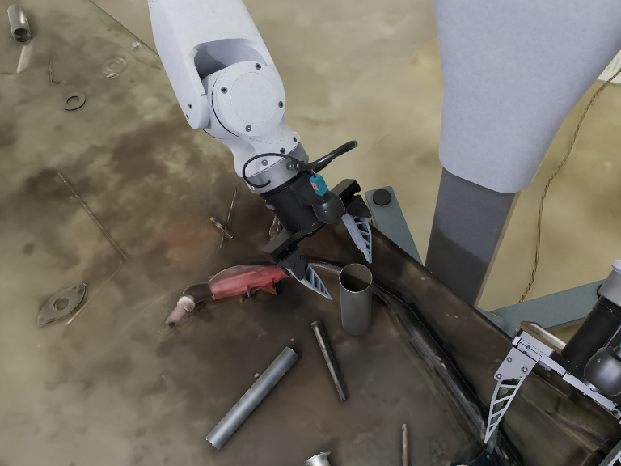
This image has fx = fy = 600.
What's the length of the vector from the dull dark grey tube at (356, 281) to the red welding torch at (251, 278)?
16.6 centimetres

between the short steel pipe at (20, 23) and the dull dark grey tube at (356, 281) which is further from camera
the short steel pipe

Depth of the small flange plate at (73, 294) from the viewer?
90.6 centimetres

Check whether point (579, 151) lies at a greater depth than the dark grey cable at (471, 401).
yep

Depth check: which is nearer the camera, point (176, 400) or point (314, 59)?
point (176, 400)

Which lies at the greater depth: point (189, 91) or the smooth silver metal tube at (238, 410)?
the smooth silver metal tube at (238, 410)

